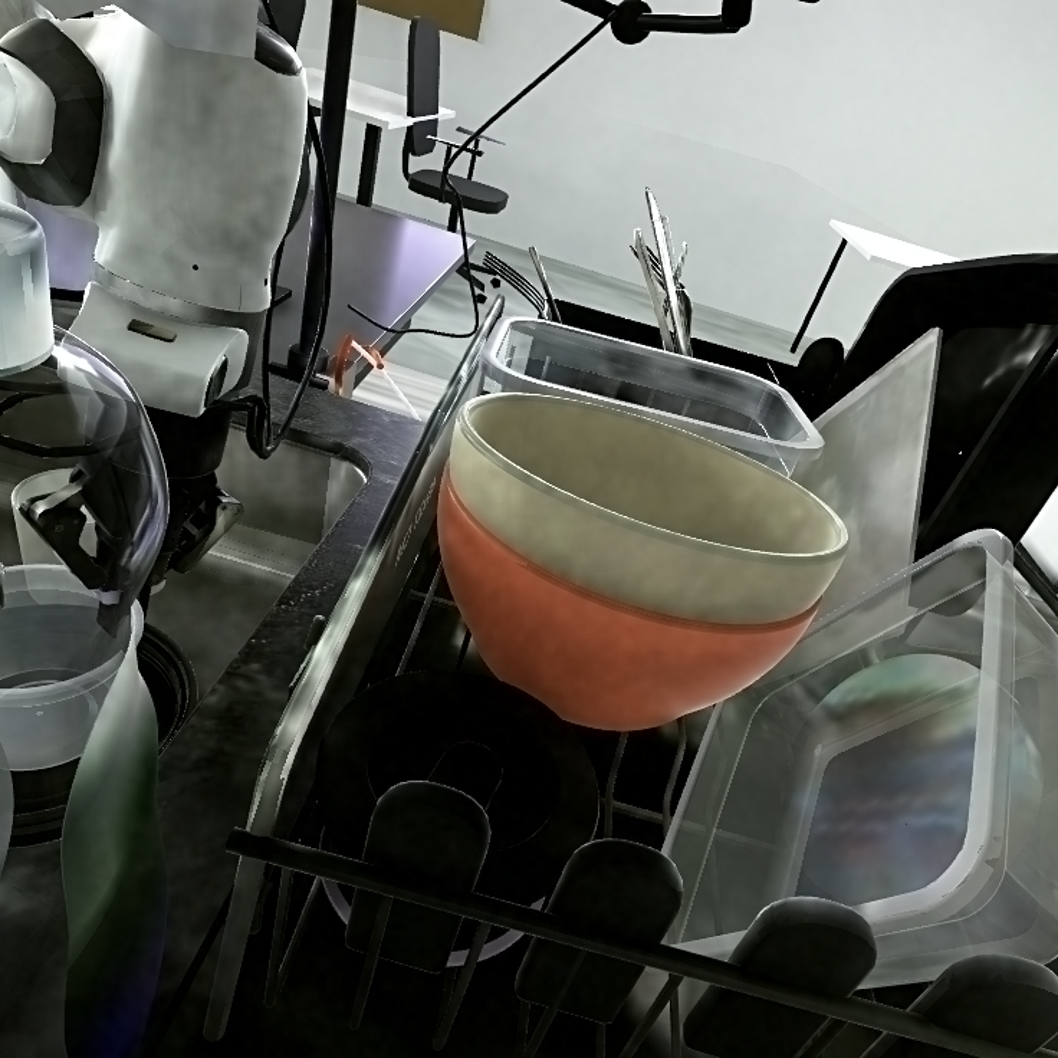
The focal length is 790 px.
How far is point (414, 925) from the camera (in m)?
0.191
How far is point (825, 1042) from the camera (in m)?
0.195
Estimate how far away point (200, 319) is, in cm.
40.2
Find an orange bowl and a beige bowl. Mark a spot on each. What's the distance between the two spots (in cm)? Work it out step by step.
Orange bowl: at (706, 663), depth ≈ 25.5 cm
Beige bowl: at (732, 522), depth ≈ 35.6 cm
Gap in the image plane ≈ 5.9 cm
Depth gap = 35.6 − 25.5 = 10.1 cm
Straight-line distance = √(gap in the image plane² + depth gap²) = √(5.9² + 10.1²) = 11.7 cm
